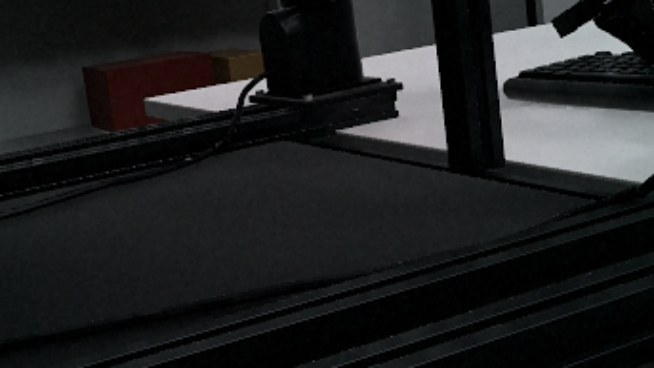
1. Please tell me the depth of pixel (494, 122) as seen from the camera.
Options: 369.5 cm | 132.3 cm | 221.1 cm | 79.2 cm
79.2 cm
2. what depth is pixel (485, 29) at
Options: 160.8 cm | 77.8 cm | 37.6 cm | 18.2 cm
77.8 cm
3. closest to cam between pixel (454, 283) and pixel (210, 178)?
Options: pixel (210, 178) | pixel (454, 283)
pixel (454, 283)
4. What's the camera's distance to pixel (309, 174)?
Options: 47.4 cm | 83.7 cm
83.7 cm
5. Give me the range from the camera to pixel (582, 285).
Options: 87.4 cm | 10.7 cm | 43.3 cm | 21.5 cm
43.3 cm
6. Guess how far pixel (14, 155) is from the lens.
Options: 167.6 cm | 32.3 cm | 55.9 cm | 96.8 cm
96.8 cm
